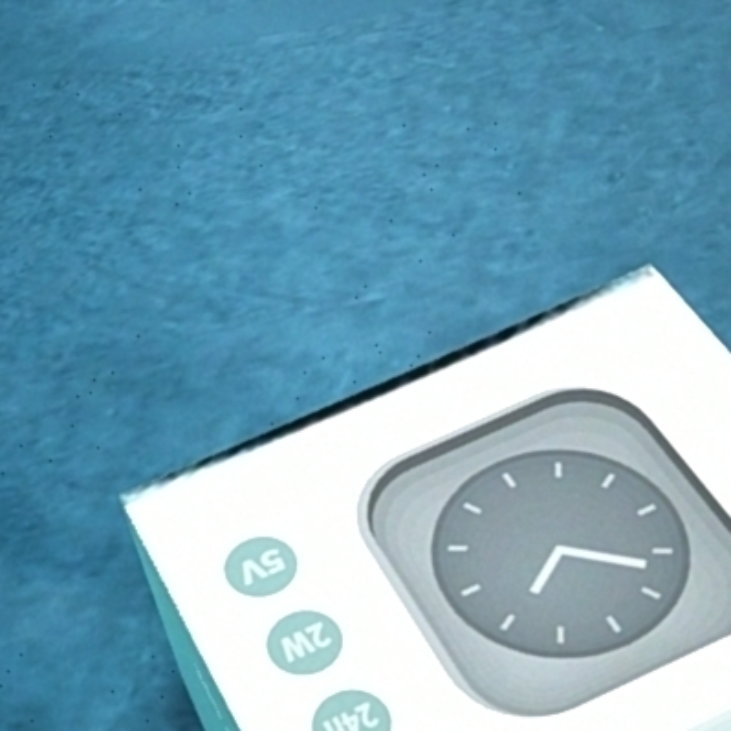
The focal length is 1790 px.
Q: Depth estimate for the point at (480, 116), please. Report lengths in mm.
A: 701
Q: Which is closer to the camera if you compare the point at (237, 556) and the point at (706, 292)?
A: point at (237, 556)
Q: What's the depth of the point at (57, 235) in this frame? Report lengths in mm.
A: 675
Q: how far away is the point at (57, 321) from the camera in this shot
Report lengths in mm.
A: 646
